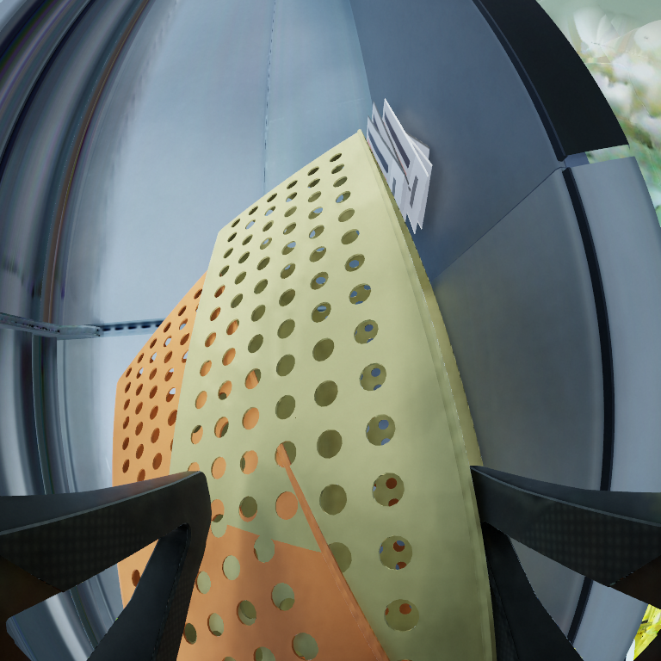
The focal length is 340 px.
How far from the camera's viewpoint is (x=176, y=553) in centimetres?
5.5

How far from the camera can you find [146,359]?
0.623ft

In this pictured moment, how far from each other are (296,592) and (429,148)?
1.004ft

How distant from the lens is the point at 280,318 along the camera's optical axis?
0.413 feet

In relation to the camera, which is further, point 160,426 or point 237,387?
point 160,426

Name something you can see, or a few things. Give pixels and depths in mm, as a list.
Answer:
- orange basket (317, 611): 62 mm

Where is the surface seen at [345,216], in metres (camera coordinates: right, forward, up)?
(0.011, 0.228, 0.080)

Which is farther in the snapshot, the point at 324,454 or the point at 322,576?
the point at 324,454

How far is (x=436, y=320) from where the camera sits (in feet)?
0.913

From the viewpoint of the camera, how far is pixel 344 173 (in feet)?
0.514

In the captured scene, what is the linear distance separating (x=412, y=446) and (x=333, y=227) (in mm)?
95

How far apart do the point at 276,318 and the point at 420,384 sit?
6.5 centimetres

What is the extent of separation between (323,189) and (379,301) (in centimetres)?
8.6

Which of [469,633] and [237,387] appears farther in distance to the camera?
[237,387]

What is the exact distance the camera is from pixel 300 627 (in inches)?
2.40

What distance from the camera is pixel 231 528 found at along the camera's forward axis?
3.51 inches

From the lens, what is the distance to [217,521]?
5.24 inches

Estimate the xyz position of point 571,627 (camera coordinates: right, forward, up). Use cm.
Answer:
(11.0, 8.3, -13.6)
